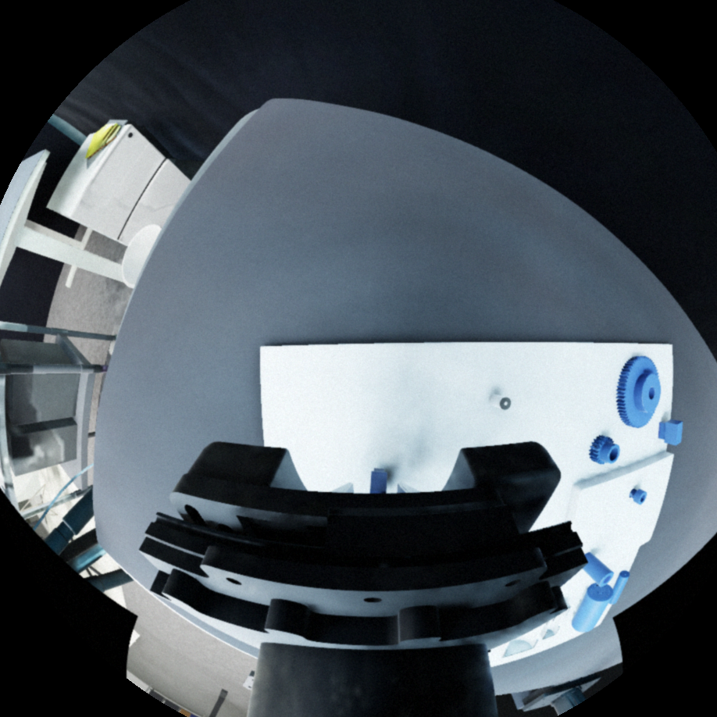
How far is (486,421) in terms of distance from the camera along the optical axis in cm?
16.5

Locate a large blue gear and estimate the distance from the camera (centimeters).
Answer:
(640, 384), 13.8 centimeters

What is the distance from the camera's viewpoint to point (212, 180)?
7.57 inches

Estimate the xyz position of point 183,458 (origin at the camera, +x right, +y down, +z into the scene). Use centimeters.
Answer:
(-14.5, 8.2, 18.7)

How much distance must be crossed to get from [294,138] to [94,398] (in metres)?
1.908

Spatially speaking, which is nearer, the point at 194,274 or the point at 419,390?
the point at 419,390

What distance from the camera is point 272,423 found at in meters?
0.175

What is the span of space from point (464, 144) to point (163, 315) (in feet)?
0.961

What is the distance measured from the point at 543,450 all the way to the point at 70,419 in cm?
134.5

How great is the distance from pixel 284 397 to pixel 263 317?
0.057 meters

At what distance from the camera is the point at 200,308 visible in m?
0.188

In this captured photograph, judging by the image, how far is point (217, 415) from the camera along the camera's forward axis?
0.606ft

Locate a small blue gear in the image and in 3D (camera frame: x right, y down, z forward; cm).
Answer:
(603,451), at (18.3, 7.0, 14.2)

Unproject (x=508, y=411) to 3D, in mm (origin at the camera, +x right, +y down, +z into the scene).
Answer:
(99, 35, 164)

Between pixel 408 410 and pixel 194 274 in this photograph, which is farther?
pixel 194 274

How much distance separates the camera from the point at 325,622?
0.030 meters

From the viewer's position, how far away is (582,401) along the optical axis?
6.25 inches

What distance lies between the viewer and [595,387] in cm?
15.8
